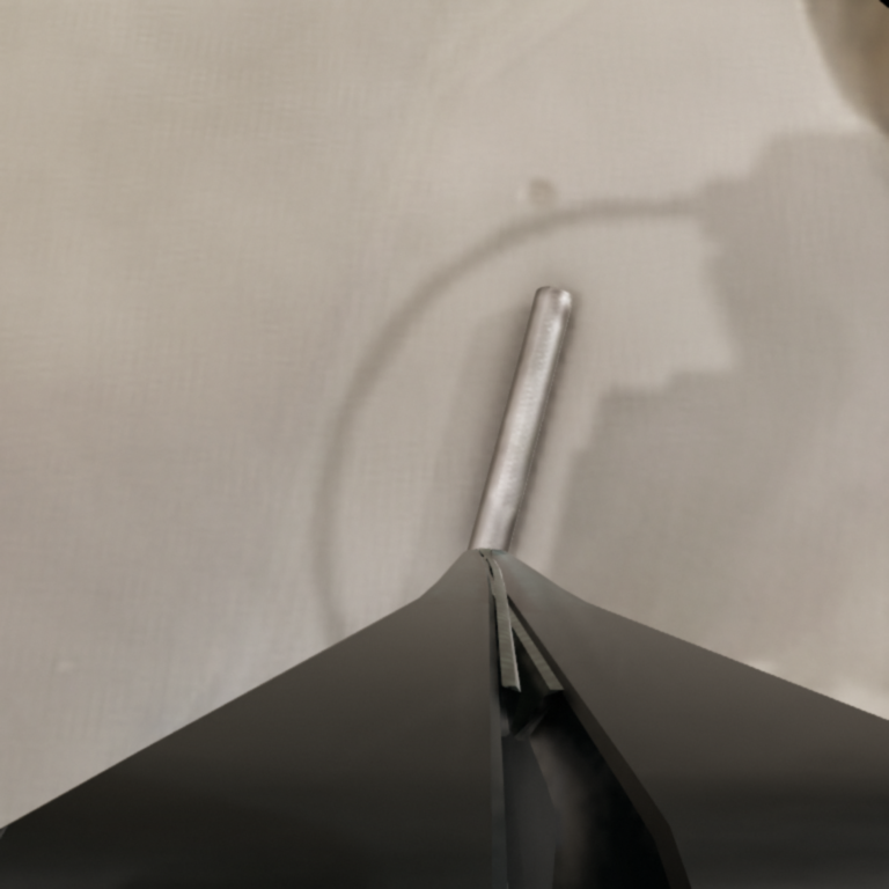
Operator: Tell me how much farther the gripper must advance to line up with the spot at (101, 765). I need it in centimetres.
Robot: 4.8 cm.
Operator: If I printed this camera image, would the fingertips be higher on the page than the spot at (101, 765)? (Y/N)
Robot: Y.
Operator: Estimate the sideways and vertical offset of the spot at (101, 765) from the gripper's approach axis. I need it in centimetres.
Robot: 9.5 cm to the left / 8.5 cm down.
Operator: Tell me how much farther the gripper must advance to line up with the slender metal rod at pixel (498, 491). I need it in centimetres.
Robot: 7.5 cm.
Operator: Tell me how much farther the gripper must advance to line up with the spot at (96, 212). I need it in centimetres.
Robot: 12.6 cm.
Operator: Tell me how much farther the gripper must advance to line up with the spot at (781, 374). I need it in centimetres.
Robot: 10.1 cm.
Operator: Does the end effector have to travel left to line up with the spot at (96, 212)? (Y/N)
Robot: Y.
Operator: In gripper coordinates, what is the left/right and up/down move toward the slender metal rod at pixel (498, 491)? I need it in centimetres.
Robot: 0.9 cm to the right / 1.8 cm down.
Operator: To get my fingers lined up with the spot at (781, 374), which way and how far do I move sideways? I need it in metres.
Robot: 0.091 m to the right.
